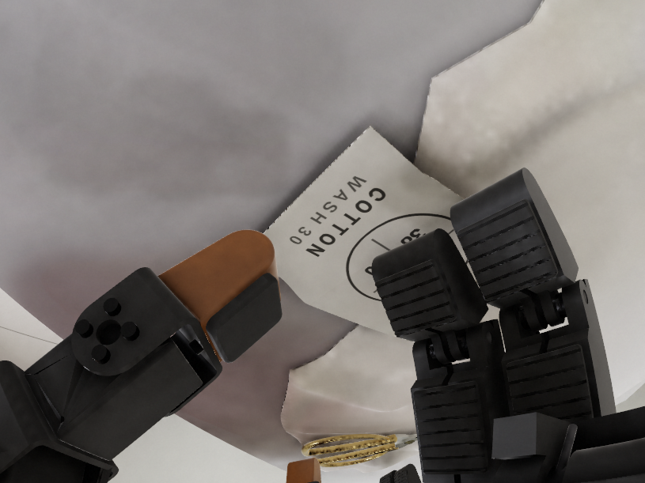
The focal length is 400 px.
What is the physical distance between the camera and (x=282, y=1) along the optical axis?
0.287 feet

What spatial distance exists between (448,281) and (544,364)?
34mm

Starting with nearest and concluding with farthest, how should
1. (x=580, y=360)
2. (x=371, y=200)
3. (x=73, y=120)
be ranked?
(x=580, y=360) < (x=73, y=120) < (x=371, y=200)

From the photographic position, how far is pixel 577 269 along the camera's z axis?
95 mm

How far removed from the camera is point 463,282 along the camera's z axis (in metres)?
0.109

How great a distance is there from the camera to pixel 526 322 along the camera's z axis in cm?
9.9

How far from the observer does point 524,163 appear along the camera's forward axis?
0.428ft

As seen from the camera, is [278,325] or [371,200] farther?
[278,325]

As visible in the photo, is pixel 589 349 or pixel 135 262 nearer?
pixel 589 349

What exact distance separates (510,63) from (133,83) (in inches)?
4.24

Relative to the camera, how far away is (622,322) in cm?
26.4

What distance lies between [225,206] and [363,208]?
0.152ft

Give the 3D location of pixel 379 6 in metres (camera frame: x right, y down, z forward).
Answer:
(0.015, -0.060, 0.091)

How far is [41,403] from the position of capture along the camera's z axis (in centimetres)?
7.0

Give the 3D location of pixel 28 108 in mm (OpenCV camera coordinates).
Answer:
(-88, -40, 94)

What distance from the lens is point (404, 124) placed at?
11.9cm

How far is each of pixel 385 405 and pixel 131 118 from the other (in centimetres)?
25.0
